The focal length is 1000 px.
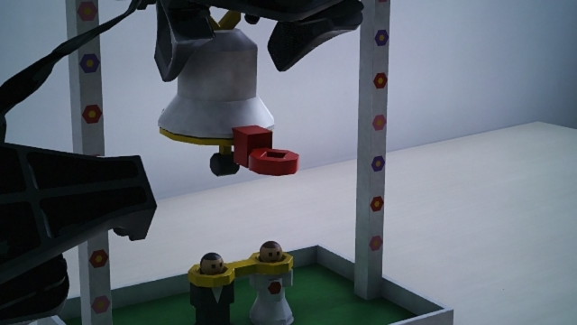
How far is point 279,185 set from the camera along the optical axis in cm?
106.0

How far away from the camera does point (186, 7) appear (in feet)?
1.817

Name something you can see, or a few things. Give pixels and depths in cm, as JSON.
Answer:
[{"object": "yellow linked rings", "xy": [284, 266], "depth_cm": 68.5}, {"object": "red octagonal ring", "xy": [259, 163], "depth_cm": 57.8}]

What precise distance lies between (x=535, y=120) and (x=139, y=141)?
62.4 centimetres

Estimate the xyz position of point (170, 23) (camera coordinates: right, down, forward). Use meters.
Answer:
(-0.064, -0.076, 0.547)

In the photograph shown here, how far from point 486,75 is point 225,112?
0.738m

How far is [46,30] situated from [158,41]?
32.3cm

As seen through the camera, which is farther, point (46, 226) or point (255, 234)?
point (255, 234)

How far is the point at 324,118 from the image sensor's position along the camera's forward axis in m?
1.127

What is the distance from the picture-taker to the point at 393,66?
1179mm

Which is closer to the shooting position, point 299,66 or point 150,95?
point 150,95

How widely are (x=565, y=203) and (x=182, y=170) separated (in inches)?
15.24

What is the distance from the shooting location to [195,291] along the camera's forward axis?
666mm

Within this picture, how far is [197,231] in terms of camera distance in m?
0.912

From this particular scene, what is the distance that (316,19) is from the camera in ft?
1.907

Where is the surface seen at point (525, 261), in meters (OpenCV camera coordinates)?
(0.199, 0.083, 0.841)

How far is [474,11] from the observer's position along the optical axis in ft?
4.098

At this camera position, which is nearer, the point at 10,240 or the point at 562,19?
the point at 10,240
